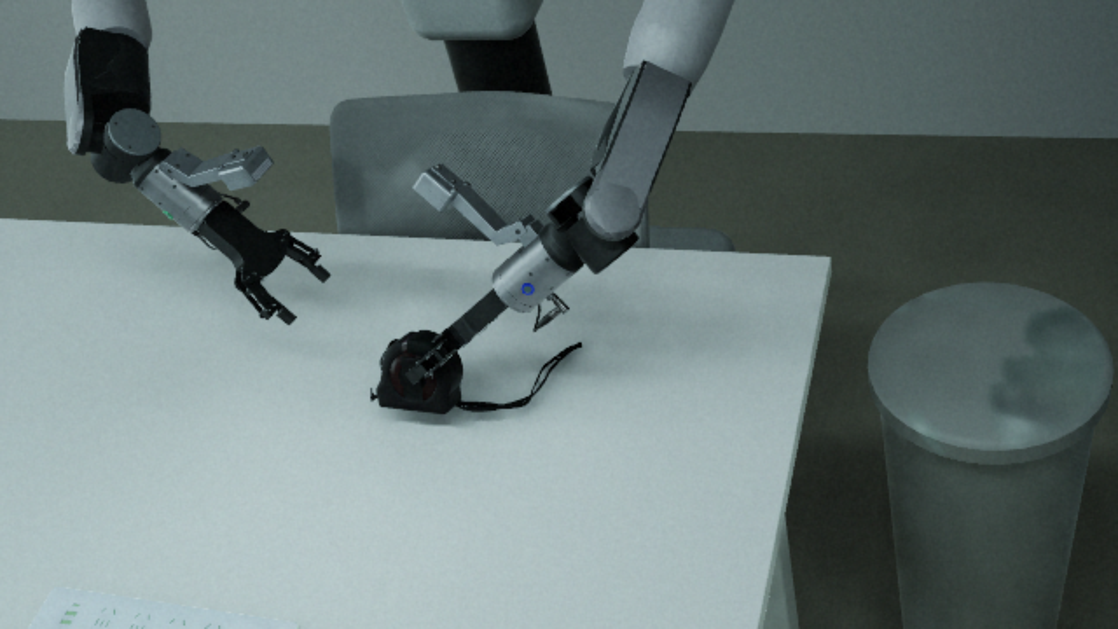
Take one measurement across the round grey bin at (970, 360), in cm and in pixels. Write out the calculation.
True span ≈ 23.0 cm
Edge pixels: (886, 456), (1089, 456)
Apparent span = 1089 − 886 = 203 px
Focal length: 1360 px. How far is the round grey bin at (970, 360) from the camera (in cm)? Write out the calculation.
Distance = focal length × true span / apparent span = 1360 × 23.0 / 203 = 154.1 cm
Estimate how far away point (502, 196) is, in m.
1.741
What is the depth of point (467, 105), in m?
1.715
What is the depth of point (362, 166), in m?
1.783
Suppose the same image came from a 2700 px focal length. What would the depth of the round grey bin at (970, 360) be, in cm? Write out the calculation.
Distance = focal length × true span / apparent span = 2700 × 23.0 / 203 = 305.9 cm
